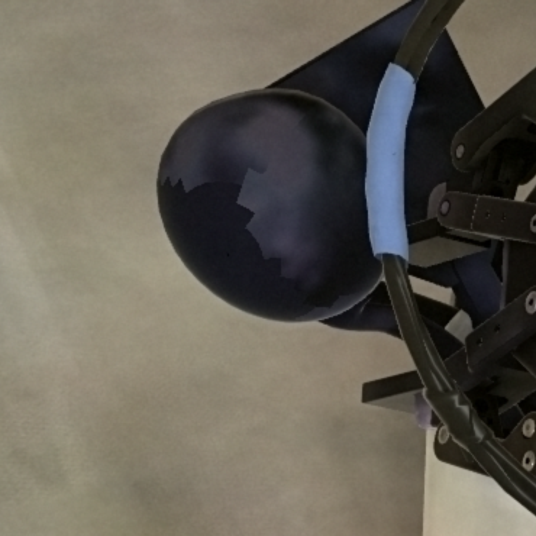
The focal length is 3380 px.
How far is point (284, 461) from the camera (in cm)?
138.8
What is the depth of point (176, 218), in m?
1.077
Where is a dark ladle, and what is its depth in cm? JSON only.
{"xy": [255, 229], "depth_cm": 105.8}
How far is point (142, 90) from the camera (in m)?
1.573
